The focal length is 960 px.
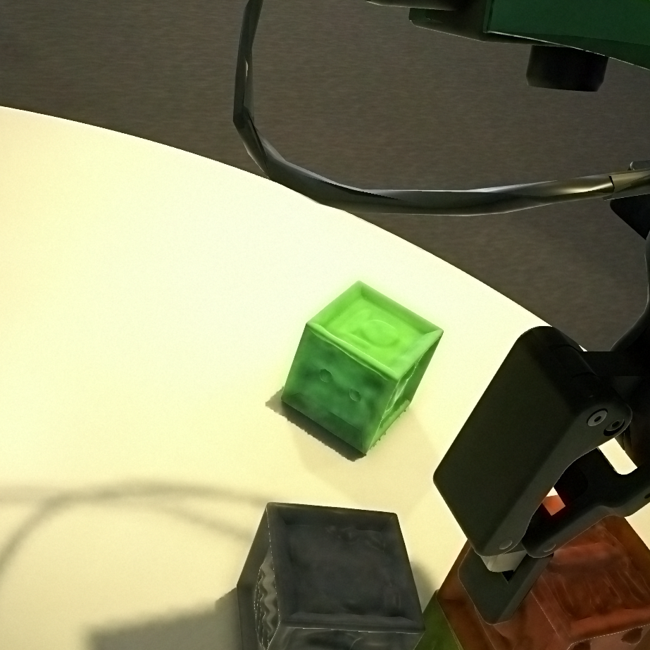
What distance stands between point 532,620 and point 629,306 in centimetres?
197.0

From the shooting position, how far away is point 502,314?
618 millimetres

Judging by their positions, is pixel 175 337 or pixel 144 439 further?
pixel 175 337

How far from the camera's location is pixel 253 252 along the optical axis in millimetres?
594

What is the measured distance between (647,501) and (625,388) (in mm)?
38

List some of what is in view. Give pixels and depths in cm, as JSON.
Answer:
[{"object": "grey building block", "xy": [311, 620], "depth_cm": 33.5}, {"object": "green building block", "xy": [354, 358], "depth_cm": 46.3}]

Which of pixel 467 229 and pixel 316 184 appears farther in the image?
pixel 467 229

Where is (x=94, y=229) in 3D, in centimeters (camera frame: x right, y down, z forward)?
(-13.6, -5.6, 56.7)

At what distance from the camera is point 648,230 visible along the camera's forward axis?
0.717 metres

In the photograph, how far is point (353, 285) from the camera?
1.643ft

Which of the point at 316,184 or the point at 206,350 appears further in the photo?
the point at 206,350

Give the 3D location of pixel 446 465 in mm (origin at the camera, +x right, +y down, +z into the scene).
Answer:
(33, 38, 261)

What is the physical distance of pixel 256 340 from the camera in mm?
530

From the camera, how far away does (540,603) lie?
303 mm

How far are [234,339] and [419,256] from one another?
17.1 cm

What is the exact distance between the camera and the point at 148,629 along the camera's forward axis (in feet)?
1.237

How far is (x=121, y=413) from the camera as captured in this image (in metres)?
0.461

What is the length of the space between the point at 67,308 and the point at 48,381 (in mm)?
57
